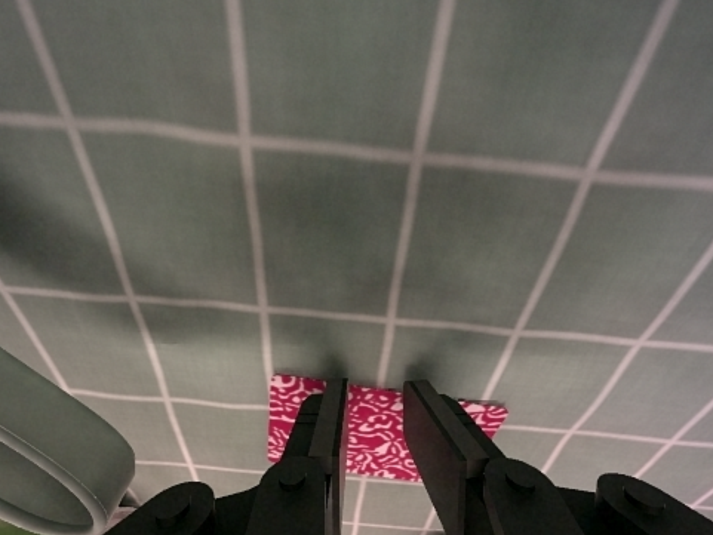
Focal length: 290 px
The point at (371, 458) or the point at (374, 303): which one is farther away from the camera?
point at (371, 458)
Which is nearer to us in this shot, the point at (469, 239) or the point at (350, 522)?
point at (469, 239)
Guess how far the point at (304, 363) is from the lens. In cm, please. Leave out the unit.
9.8
between the point at (587, 159) and the point at (200, 464) which is further from camera
point at (200, 464)
What is the distance between the point at (469, 239) and the point at (200, 464), measured point to point (cm)? Leave out the unit.
15.1
